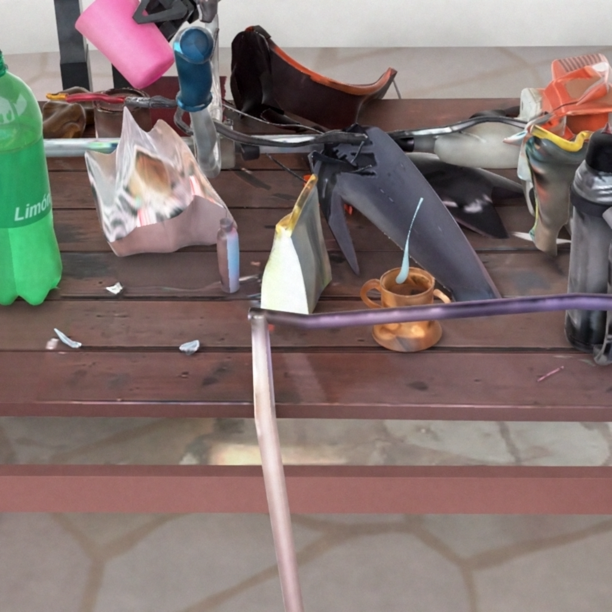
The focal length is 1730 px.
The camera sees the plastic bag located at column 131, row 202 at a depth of 225 centimetres.
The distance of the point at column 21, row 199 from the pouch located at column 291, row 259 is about 34 centimetres.
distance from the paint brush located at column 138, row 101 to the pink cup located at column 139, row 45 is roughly 13 centimetres
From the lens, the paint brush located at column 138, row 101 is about 242 centimetres away.
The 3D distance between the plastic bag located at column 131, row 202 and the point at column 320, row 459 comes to 101 centimetres.
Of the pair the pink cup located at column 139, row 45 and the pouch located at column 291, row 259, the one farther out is the pink cup.
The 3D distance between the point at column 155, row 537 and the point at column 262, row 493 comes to 45 centimetres.
